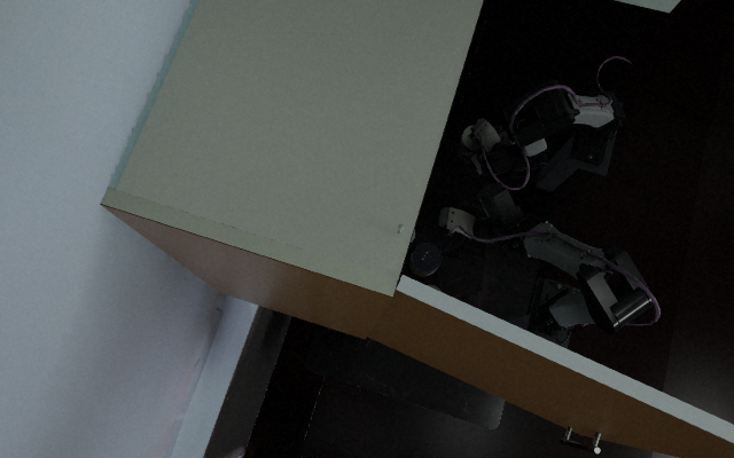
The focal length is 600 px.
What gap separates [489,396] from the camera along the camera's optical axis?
1.794 metres

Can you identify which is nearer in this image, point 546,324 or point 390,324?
point 390,324

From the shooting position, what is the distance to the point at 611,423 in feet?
2.535

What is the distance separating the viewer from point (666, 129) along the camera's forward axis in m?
2.885

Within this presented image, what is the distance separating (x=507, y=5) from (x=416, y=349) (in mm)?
2468

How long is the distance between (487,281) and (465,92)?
4.269 feet

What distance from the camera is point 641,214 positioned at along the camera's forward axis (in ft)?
9.071

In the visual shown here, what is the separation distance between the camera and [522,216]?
1.260 meters

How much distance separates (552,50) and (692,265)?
1210mm

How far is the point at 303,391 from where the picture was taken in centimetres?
244.8

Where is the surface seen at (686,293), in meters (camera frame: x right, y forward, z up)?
(1.425, 2.677, -0.289)

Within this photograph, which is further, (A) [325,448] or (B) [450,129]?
(A) [325,448]

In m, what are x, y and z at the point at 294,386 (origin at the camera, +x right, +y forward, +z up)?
(-0.298, 2.451, -0.644)

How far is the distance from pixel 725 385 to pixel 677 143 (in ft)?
3.677

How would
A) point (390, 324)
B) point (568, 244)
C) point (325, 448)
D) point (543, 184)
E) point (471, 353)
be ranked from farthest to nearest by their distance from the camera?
point (325, 448), point (543, 184), point (568, 244), point (390, 324), point (471, 353)

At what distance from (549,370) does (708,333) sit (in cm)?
243.9

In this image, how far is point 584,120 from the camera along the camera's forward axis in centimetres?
133.4

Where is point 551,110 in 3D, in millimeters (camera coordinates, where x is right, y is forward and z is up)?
(372, 1212, 240)

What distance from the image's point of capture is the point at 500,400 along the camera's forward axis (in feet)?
5.881

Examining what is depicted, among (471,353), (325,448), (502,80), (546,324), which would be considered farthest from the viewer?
(502,80)

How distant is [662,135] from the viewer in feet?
9.435

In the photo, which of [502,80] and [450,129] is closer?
[450,129]

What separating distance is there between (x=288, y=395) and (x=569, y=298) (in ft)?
5.002
